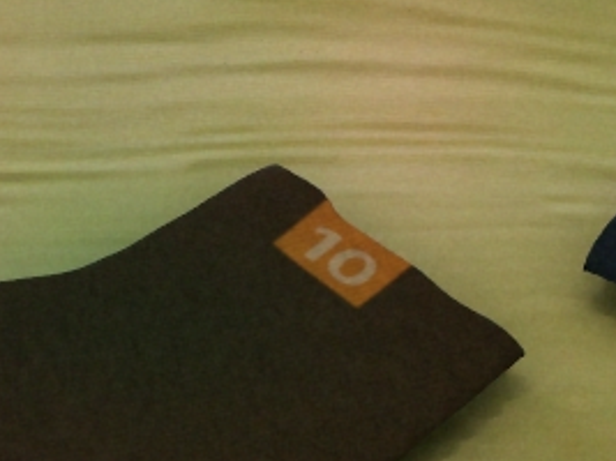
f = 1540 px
What's the depth of the brown sock at (109,409) in this frame, in cm? -> about 29.8 centimetres
The surface at (72,425) and the surface at (95,132): which of them is farther from the lens? -> the surface at (95,132)
How far away from the viewer does the surface at (114,74) sit, in cm? -> about 40.8 centimetres
Estimate how far the brown sock at (109,409) lies from the surface at (14,335) in the physical scene. Use cm. -> about 2.7 centimetres
What is the Euclidean distance between the surface at (72,425) and the surface at (95,132), in cm? -> about 11.3 centimetres
What's the distance from my viewpoint to the surface at (116,381), in cm? -> about 30.4 centimetres
